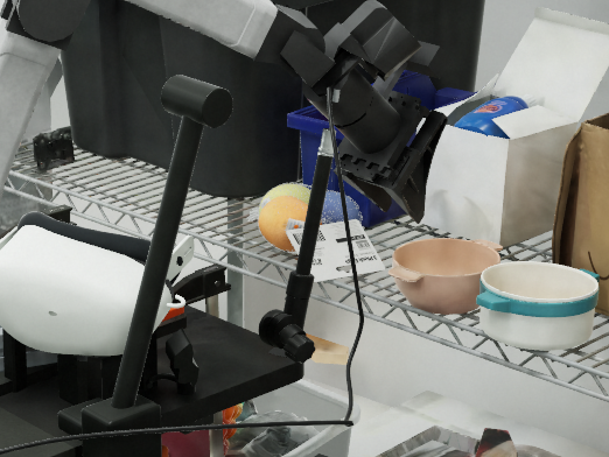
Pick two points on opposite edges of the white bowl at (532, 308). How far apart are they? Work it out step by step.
Physical size ~ 12.6 cm
Edge pixels: (477, 297), (593, 313)
Size in the image = sqrt((593 - 477)**2 + (313 - 297)**2) = 117 px
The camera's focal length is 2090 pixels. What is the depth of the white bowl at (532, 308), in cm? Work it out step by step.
Distance = focal length * physical size / size in the image = 2090 * 12.6 / 117 = 225.1 cm
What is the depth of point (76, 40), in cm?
276.8
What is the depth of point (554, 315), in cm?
215.7
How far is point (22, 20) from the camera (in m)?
2.002
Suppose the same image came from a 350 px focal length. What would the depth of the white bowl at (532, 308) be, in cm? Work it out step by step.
Distance = focal length * physical size / size in the image = 350 * 12.6 / 117 = 37.7 cm
